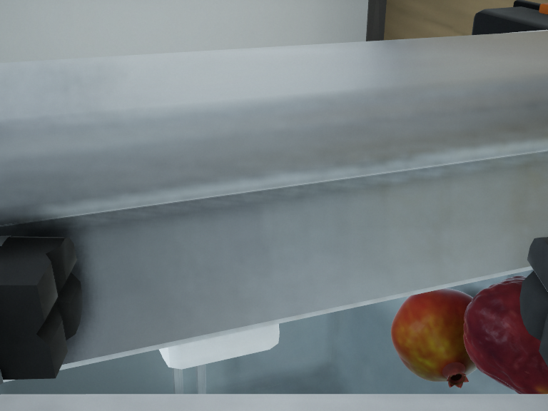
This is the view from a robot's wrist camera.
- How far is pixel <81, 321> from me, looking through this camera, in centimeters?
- Maybe 12.2cm.
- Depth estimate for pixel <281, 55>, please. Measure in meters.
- Roughly 0.225m from the viewpoint.
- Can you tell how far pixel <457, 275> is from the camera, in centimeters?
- It's roughly 15.2cm from the lens.
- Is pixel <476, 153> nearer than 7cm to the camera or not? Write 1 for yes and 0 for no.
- 0
